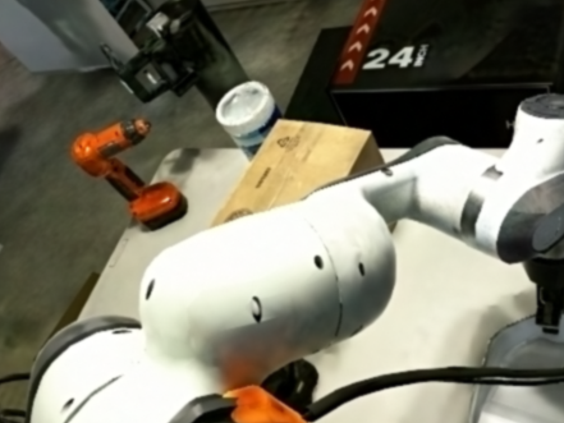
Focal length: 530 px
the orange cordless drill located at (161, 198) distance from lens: 1.18 m
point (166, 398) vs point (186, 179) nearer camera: point (166, 398)
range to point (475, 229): 0.50 m
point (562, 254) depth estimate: 0.57 m
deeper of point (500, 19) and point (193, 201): point (500, 19)
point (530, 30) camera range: 1.60 m
